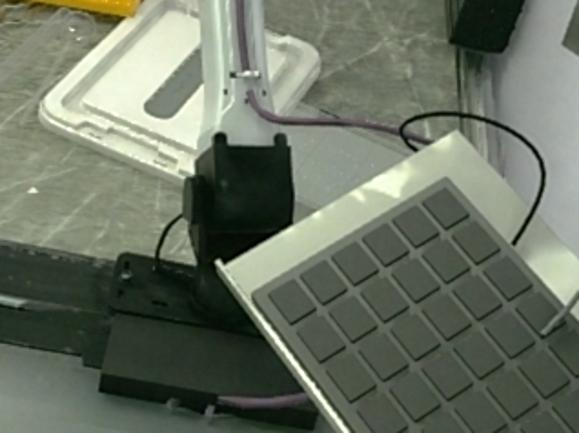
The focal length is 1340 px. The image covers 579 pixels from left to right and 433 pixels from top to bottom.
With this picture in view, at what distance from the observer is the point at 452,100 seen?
1522 mm

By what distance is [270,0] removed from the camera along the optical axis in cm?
160.4

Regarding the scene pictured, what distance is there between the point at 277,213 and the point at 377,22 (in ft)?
1.89

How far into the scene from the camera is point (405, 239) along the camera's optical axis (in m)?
0.77

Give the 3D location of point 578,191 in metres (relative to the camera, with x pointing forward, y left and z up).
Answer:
(1.249, -0.270, 0.023)

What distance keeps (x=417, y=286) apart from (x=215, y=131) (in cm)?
38.7

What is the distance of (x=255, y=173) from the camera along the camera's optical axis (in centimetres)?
109.2

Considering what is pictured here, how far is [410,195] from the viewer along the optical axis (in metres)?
0.80

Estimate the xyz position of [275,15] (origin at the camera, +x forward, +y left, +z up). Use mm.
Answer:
(1583, 16, 238)

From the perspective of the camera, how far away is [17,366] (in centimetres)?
110.9

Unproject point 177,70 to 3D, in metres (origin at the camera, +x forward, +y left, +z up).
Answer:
(1.435, 0.120, 0.157)

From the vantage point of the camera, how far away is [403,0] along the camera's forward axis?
5.463 ft

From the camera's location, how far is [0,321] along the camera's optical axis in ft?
3.74

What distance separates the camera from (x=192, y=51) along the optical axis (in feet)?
4.79
